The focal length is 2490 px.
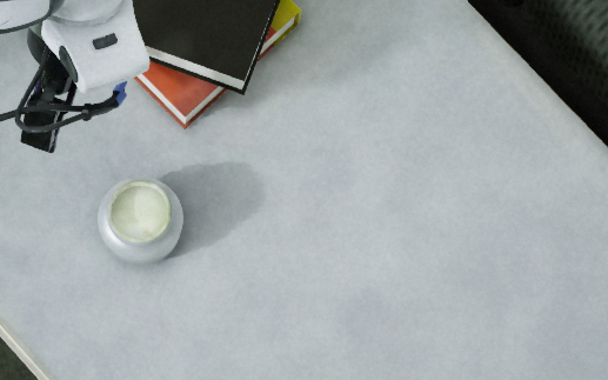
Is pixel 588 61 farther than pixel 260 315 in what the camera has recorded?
Yes

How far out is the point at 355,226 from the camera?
2.378 m

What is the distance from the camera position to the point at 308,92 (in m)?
2.411

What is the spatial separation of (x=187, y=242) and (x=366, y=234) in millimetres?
170

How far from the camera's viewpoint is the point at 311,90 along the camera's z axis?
94.94 inches

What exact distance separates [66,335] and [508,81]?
19.40 inches

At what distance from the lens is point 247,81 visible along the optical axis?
2.363 m

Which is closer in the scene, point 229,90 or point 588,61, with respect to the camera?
point 229,90

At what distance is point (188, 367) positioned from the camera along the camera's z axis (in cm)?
233.7

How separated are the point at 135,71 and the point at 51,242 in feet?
1.062

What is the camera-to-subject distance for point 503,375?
234.7cm

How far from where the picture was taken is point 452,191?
2.391 metres

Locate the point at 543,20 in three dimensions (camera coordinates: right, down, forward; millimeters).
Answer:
(250, -176, 2589)

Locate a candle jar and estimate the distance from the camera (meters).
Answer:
(131,230), 2.320 meters

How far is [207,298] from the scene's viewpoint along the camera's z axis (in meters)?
2.355

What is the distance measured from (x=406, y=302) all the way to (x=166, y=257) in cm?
23.1

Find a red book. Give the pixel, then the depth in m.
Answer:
(182,92), 2.360 m

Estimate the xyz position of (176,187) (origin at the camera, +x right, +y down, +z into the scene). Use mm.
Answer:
(-121, -2, 2381)
